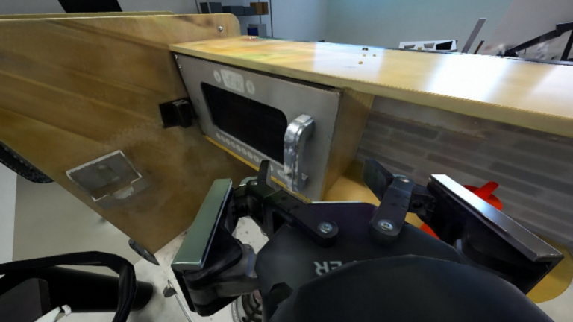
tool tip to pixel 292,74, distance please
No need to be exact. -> 3 inches
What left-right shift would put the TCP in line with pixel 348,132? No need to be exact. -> right by 2 inches
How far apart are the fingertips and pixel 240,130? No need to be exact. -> 7 inches
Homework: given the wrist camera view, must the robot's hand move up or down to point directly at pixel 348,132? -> up
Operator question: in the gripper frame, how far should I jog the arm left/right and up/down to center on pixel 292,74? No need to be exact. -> left by 1 inch / up by 3 inches
